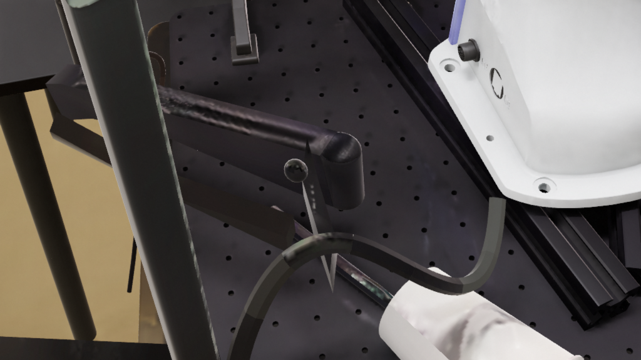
distance camera to point 495,195: 0.67 m
distance from camera to point 134,242: 0.78 m
depth reading for point 428,164: 0.71 m
distance from camera to point 385,212: 0.68 m
line length point 363,115 to point 385,212: 0.10 m
